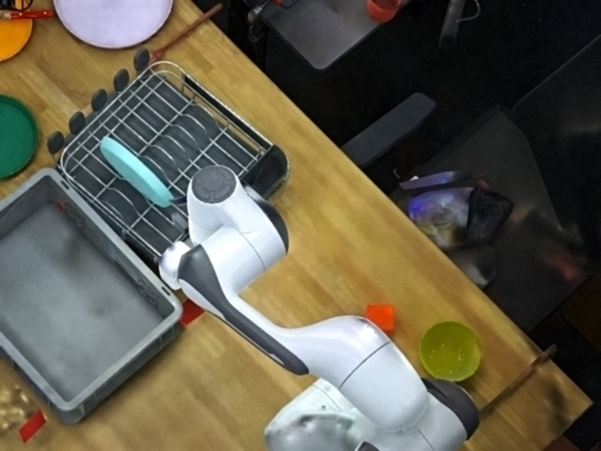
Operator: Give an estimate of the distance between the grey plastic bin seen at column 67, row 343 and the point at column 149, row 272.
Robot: 0.7ft
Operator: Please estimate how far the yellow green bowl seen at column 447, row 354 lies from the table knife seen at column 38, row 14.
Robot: 3.5ft
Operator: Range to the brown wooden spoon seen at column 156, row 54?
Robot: 11.4ft
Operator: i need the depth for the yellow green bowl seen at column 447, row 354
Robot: 10.9ft
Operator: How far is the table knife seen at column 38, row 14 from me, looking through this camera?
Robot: 11.4ft
